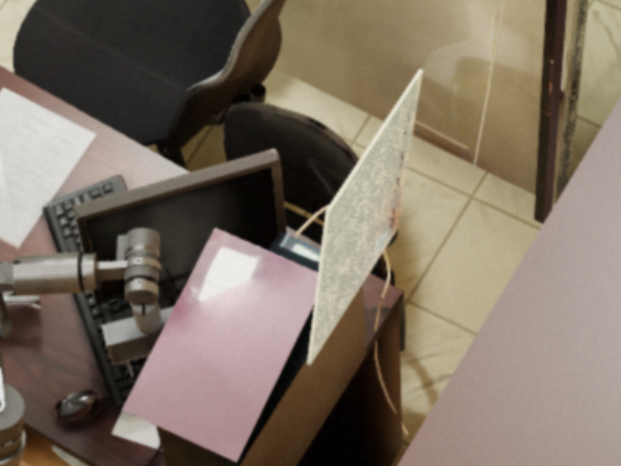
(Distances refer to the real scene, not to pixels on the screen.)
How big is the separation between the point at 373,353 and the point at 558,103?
0.75m

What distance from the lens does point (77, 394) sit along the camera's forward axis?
14.932 ft

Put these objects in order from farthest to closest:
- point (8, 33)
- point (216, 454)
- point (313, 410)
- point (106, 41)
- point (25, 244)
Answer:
point (8, 33), point (106, 41), point (25, 244), point (313, 410), point (216, 454)

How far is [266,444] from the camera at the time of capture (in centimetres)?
422.7

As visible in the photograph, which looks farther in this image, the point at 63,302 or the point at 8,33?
the point at 8,33

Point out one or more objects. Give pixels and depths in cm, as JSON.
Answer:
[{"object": "pink rectangular panel", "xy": [200, 349], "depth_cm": 420.0}, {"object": "black mouse", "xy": [87, 400], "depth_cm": 454.4}, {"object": "white form", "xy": [11, 150], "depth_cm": 481.3}]

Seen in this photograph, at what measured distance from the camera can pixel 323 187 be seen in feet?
16.01

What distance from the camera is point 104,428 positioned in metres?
4.54

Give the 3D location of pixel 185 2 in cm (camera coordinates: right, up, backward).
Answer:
(-26.6, 49.1, -528.3)

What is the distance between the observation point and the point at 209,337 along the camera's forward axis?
420.9 cm

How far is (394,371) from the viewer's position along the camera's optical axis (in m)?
4.89

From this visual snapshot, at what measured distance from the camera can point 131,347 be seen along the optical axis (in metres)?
4.36

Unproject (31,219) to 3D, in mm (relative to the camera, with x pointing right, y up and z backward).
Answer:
(-534, 25, -4743)

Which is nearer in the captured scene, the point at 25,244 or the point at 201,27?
the point at 25,244

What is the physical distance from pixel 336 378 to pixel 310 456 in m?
0.22

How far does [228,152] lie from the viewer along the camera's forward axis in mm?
4956

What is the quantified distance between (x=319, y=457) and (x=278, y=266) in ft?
1.85

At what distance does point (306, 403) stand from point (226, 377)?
0.22 meters
